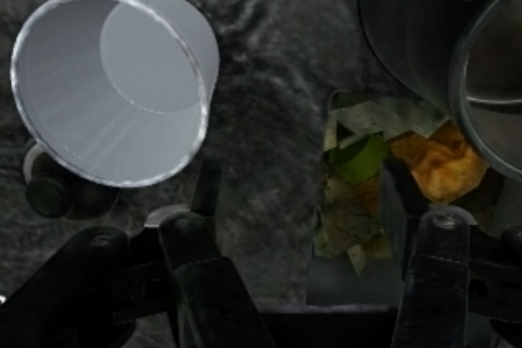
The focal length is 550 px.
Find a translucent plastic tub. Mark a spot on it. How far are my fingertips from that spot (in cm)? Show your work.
Where the fingertips would meet: pixel (301, 179), depth ≈ 18.5 cm
Translucent plastic tub: pixel (82, 86), depth ≈ 36.8 cm
Ahead = object depth − fingertip depth = 36.8 − 18.5 = 18.3 cm
Right of the fingertips ≈ -13.6 cm
Down from the fingertips ≈ -3.5 cm
Straight-line distance = √(ahead² + right² + down²) = √(18.3² + (-13.6)² + (-3.5)²) = 23.1 cm
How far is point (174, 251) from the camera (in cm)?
12.5
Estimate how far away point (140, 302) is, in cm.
13.3
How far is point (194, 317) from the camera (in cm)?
10.0
